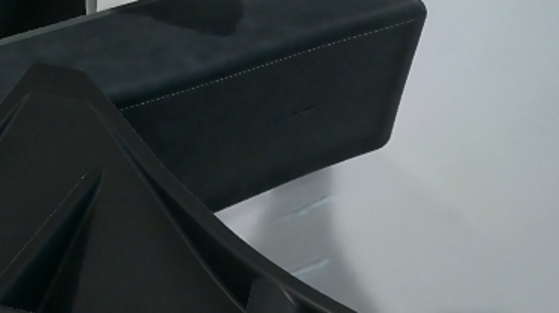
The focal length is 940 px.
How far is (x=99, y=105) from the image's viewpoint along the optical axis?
0.181 meters

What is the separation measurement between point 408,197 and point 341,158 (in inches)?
5.91

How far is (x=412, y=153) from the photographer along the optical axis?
40.9cm

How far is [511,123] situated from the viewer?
16.75 inches

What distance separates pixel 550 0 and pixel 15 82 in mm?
377

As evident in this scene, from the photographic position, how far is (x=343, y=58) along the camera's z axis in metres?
0.217

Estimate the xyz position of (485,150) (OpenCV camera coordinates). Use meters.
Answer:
(0.088, -0.002, 0.411)

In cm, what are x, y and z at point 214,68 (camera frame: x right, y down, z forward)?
(-1.4, -1.8, 19.5)

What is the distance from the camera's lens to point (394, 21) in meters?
0.214

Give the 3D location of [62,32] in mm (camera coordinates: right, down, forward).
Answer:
(-46, -26, 198)

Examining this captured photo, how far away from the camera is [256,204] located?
38.3cm

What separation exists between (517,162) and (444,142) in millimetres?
31

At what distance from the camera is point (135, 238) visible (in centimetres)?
15.6

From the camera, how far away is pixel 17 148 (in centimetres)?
16.9

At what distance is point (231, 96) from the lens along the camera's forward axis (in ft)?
0.674

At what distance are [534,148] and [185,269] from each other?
290mm
